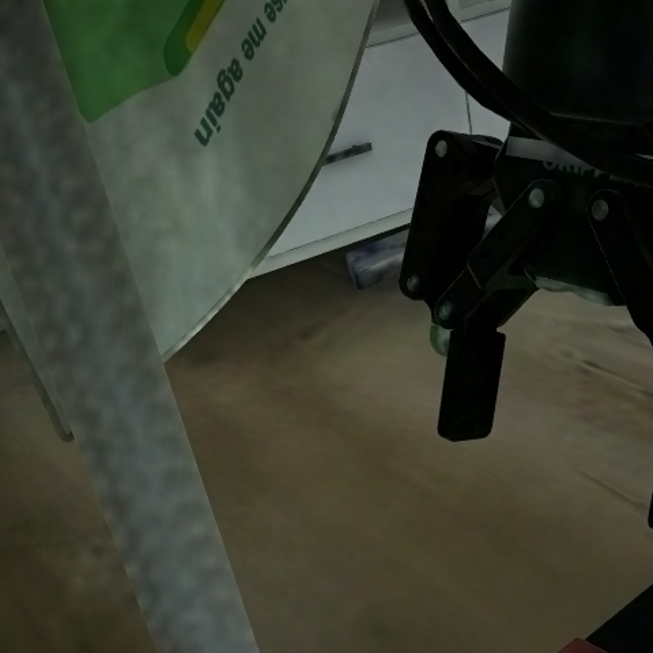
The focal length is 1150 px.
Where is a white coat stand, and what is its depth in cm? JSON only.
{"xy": [188, 597], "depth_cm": 45.1}
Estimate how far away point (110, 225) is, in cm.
39.7
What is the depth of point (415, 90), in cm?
174.7
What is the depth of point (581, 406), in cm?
140.5
